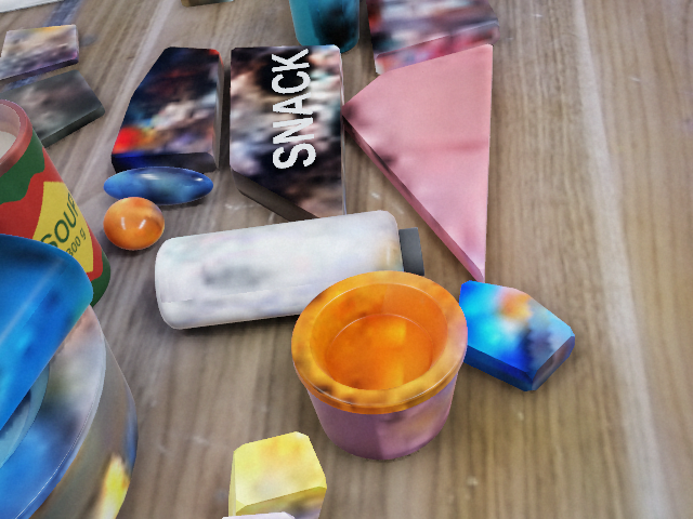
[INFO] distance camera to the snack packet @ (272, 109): 46.2 centimetres
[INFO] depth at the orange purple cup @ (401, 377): 30.6 centimetres
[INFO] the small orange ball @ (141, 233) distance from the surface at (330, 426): 15.3 centimetres
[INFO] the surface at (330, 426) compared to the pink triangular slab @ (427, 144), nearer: the surface at (330, 426)
